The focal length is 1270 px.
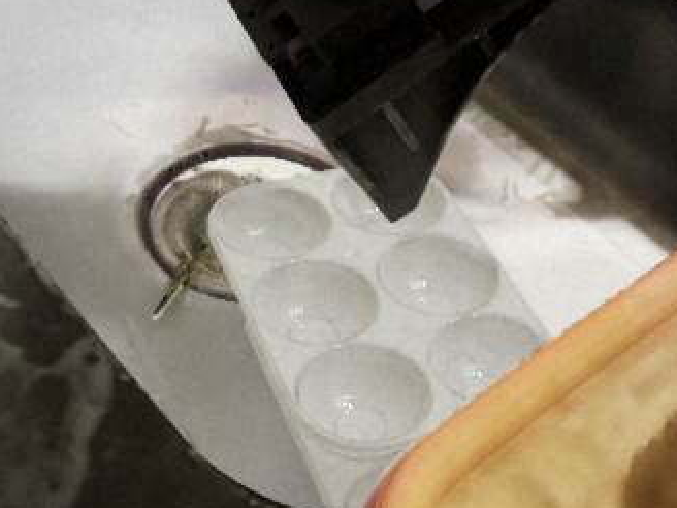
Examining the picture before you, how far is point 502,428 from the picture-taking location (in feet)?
0.696

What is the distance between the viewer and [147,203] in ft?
1.849

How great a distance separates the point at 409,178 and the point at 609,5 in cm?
15.4

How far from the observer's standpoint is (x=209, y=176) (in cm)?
57.9

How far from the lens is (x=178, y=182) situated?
1.879 ft

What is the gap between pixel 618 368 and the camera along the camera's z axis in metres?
0.229

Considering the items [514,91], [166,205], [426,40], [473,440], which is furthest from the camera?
[514,91]

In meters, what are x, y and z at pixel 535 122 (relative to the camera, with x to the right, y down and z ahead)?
(0.093, -0.062, 0.601)

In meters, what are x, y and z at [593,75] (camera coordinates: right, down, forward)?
(0.115, -0.080, 0.573)

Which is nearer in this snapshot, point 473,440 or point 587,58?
point 473,440

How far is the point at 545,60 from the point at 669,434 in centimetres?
39.6

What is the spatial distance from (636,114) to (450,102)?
0.500ft

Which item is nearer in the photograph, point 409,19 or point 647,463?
point 647,463

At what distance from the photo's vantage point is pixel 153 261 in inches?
21.10

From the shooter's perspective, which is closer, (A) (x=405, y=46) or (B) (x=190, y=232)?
(A) (x=405, y=46)

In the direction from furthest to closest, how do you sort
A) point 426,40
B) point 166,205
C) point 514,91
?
point 514,91 > point 166,205 > point 426,40

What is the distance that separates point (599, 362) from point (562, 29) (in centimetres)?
37.7

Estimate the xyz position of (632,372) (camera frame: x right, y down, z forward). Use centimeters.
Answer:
(5.3, 2.1, 22.9)

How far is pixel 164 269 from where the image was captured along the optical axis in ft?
1.757

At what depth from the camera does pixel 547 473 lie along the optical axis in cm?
21.1

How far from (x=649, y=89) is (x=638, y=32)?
2.5 cm

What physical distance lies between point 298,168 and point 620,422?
38.0cm

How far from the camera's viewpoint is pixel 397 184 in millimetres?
458
